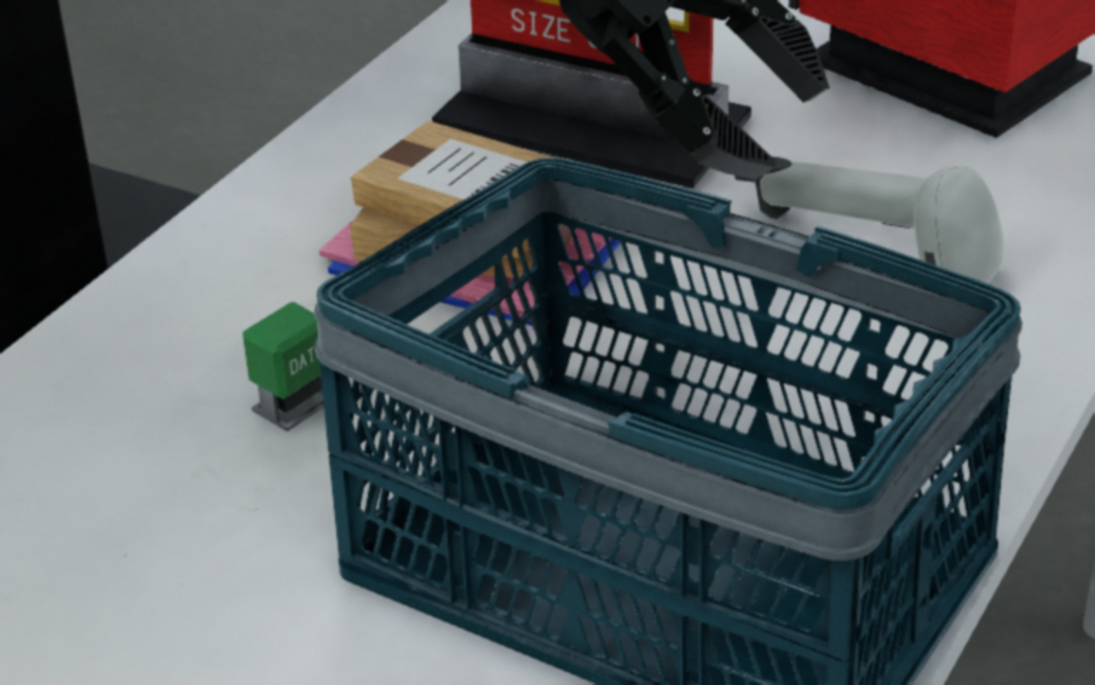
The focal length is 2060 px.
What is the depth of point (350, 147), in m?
1.504
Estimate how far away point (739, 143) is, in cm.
131.7
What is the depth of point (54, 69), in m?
1.889
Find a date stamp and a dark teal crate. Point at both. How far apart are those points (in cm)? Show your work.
Date stamp: pixel (295, 371), depth ≈ 122.2 cm
Dark teal crate: pixel (569, 530), depth ≈ 102.5 cm
Offset across the image ≈ 17.7 cm
Depth offset = 122.2 - 102.5 = 19.7 cm
Distance = √(offset across the image² + depth offset²) = √(17.7² + 19.7²) = 26.5 cm
